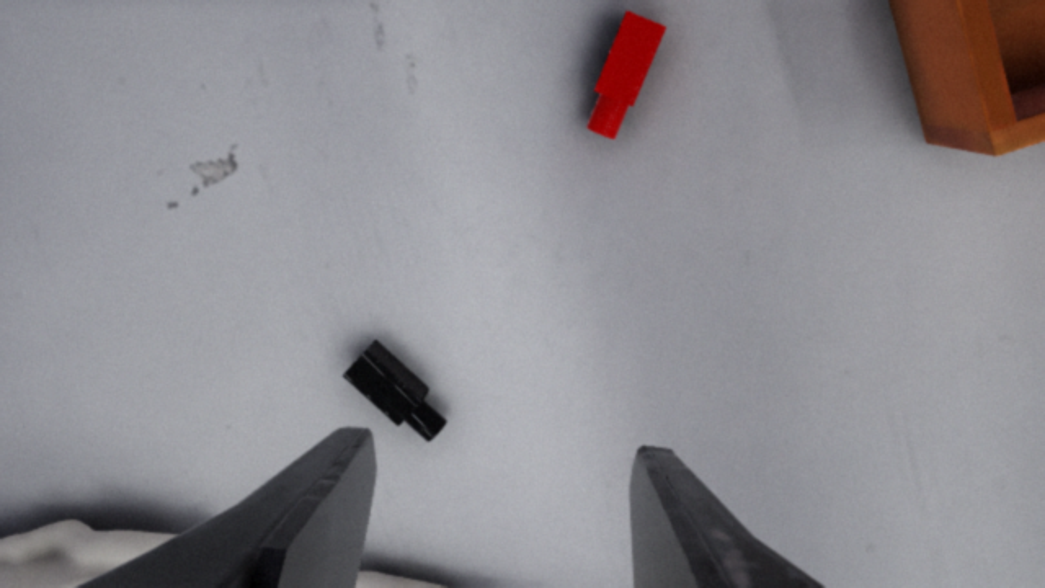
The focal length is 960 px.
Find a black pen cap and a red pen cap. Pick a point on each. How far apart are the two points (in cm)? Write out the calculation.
Black pen cap: pixel (386, 391), depth ≈ 28.8 cm
Red pen cap: pixel (609, 106), depth ≈ 26.7 cm
Gap in the image plane ≈ 10.5 cm
Depth gap = 28.8 - 26.7 = 2.1 cm
Straight-line distance = √(gap in the image plane² + depth gap²) = √(10.5² + 2.1²) = 10.7 cm
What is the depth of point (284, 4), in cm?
27.8
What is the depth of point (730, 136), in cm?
27.7
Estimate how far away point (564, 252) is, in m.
0.288
